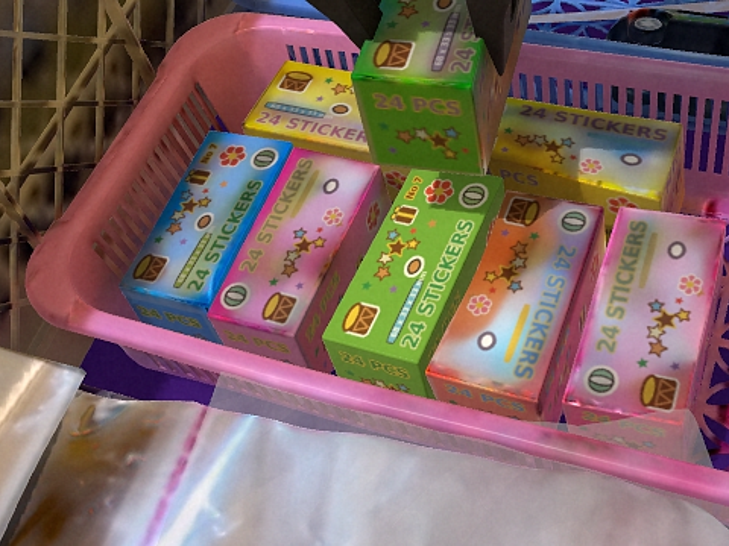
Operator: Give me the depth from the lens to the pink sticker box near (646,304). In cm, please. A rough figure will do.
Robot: 28
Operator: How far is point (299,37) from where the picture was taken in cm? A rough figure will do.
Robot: 36
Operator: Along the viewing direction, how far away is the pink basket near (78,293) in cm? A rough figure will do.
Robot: 31
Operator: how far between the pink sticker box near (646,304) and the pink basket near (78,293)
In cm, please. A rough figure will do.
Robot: 16
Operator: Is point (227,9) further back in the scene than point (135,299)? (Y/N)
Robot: Y.
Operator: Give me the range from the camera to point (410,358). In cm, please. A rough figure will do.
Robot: 29
